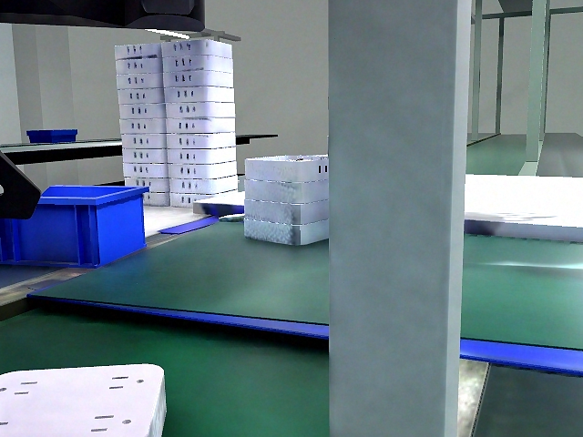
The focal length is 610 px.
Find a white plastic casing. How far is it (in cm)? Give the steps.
Pixel: (192, 173)
Edge pixels: (168, 171), (236, 169)
Apparent size = √((236 − 168)² + (171 − 169)²) = 68 px
True size ≈ 12.0 cm
Distance from the camera = focal length × true size / apparent size = 610 × 12.0 / 68 = 107.6 cm
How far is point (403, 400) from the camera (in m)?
0.191
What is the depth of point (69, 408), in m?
0.294
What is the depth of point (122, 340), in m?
0.456
